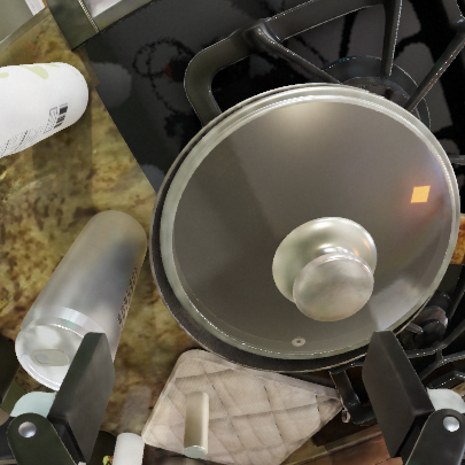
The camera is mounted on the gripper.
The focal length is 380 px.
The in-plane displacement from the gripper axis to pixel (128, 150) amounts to 7.8 cm to the left and 2.7 cm up.
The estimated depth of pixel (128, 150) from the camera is 29.1 cm.
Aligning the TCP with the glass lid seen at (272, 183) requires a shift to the right.
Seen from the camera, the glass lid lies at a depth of 19.2 cm.
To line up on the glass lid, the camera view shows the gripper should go up.
